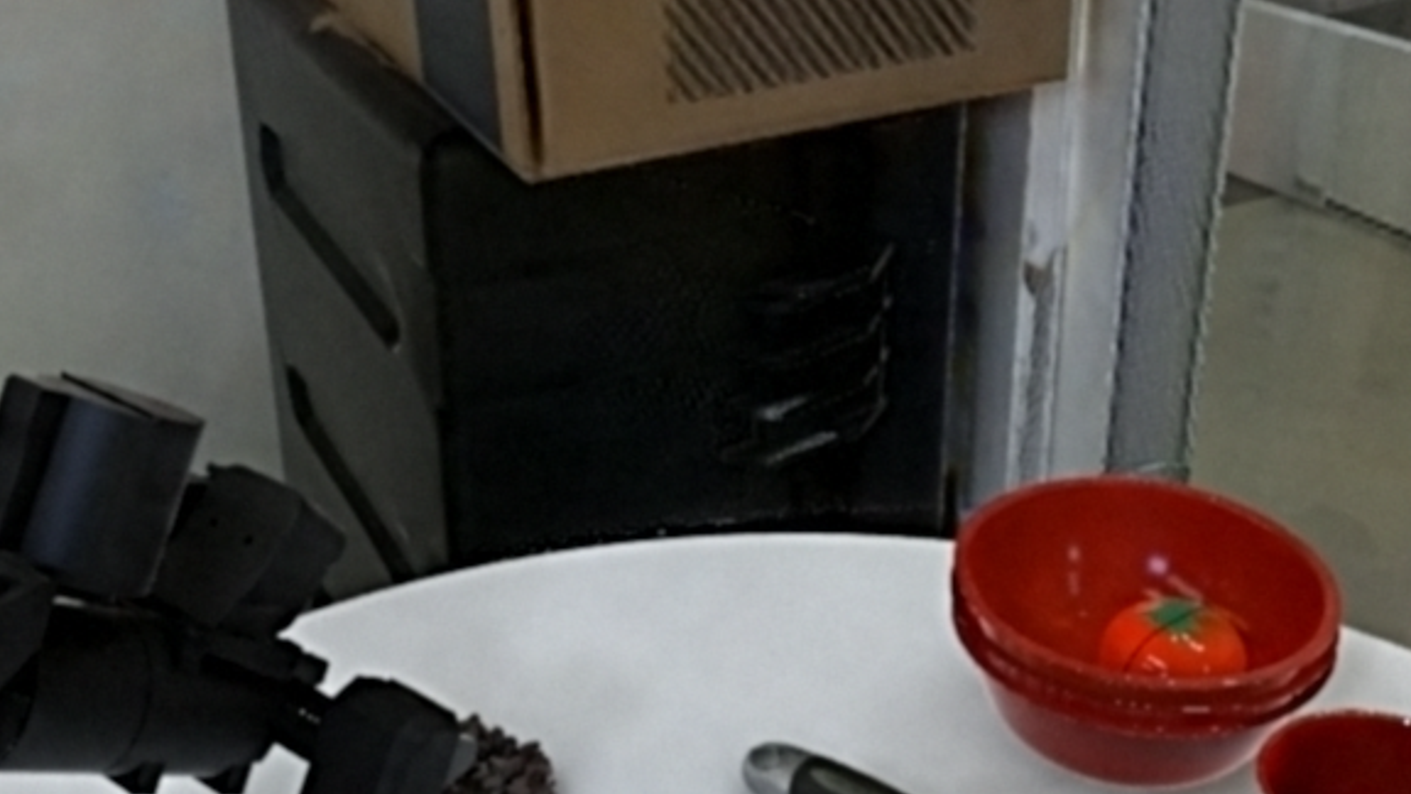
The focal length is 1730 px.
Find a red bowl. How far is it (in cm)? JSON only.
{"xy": [1083, 552], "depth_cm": 82.7}
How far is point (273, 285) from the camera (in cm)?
144.3
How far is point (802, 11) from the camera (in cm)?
91.2
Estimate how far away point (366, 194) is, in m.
1.09
